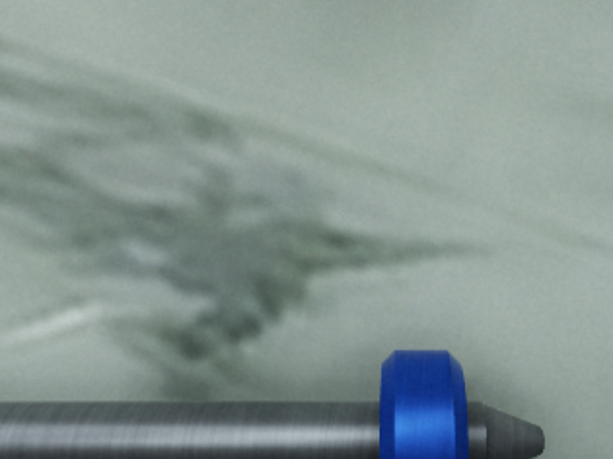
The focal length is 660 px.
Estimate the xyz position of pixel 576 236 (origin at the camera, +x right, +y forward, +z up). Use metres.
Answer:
(0.044, 0.102, -0.001)

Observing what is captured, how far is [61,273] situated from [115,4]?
0.043m

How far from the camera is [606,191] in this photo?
10.1 cm

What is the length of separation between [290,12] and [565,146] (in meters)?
0.047

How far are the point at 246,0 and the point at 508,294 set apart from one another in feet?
0.200

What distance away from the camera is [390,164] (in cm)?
10.5

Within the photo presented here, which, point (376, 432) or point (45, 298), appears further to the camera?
point (45, 298)

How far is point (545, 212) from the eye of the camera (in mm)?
102

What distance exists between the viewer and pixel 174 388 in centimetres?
11.7

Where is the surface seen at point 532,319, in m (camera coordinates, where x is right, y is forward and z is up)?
(0.038, 0.106, -0.015)

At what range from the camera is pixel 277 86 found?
10.5 centimetres

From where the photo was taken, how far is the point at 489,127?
101mm

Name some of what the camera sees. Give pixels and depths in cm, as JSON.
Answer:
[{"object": "grey rod", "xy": [292, 438], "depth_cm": 9.4}]

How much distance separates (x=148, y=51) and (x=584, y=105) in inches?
2.64

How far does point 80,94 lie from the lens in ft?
0.359

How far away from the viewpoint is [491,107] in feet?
0.331
